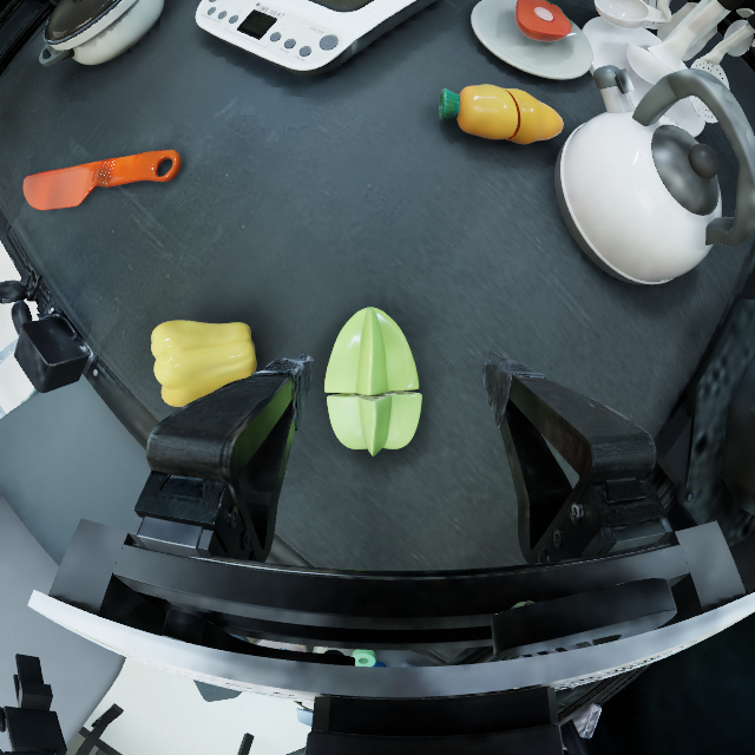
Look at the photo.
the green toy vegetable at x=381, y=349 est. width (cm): 4.0
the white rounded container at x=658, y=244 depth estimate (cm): 16.6
